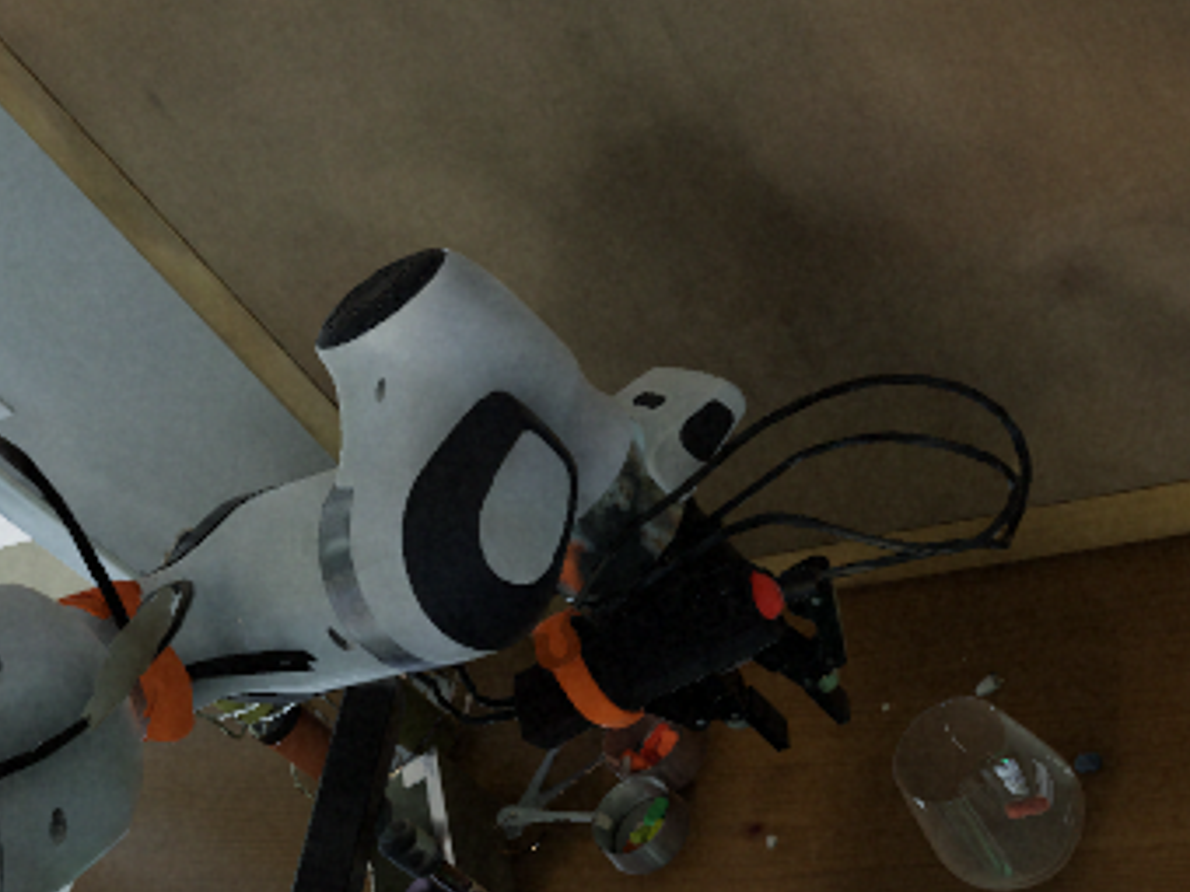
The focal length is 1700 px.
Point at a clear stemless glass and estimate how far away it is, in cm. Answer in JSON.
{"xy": [967, 816], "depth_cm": 90.6}
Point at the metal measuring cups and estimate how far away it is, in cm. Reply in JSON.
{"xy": [614, 823], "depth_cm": 119.2}
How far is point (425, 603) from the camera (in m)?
0.678
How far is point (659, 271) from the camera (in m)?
1.023
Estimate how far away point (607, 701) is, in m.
0.769
